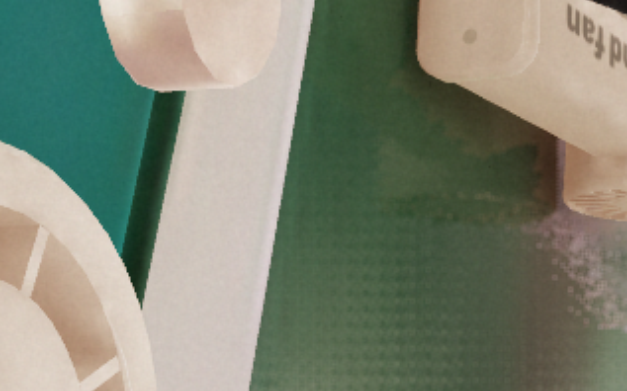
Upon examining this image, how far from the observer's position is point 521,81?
357 mm

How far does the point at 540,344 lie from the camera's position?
1.451 feet

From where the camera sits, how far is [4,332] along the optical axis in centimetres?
13.0

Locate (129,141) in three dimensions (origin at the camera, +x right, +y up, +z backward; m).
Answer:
(-0.032, 0.009, -0.250)

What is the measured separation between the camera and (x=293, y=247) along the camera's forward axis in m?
0.301

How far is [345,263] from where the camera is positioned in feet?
1.059

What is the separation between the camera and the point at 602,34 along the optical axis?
38.3 cm

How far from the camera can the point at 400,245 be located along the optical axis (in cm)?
35.0

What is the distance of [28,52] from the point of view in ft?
0.738

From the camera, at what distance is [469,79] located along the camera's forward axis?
35.5 centimetres

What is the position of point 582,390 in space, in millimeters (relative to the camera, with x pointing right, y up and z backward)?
(86, -62, -478)
